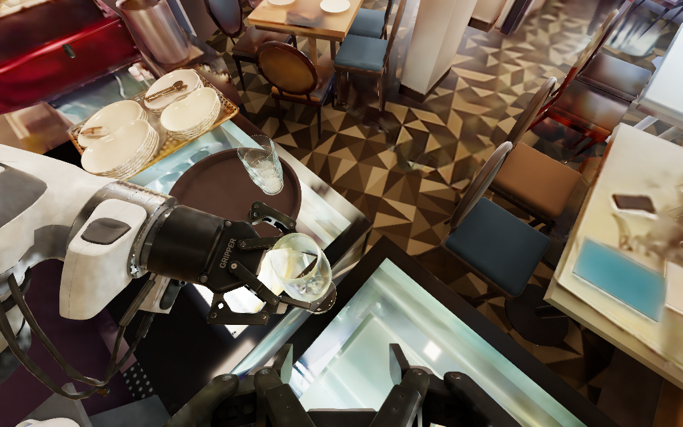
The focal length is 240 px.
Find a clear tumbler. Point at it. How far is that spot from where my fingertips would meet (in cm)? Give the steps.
Where the fingertips would meet: pixel (341, 354), depth ≈ 17.9 cm
Clear tumbler: pixel (265, 152), depth ≈ 59.3 cm
Ahead = object depth - fingertip depth = 59.3 - 17.9 = 41.4 cm
Right of the fingertips ≈ -18.8 cm
Down from the fingertips ≈ -25.6 cm
Straight-line distance = √(ahead² + right² + down²) = √(41.4² + (-18.8)² + (-25.6)²) = 52.2 cm
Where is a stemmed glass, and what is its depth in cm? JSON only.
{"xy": [309, 261], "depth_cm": 32.7}
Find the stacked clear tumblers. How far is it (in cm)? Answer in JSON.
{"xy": [277, 185], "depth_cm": 62.3}
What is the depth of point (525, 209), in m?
1.550
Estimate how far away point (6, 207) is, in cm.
15.5
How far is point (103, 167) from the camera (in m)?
0.637
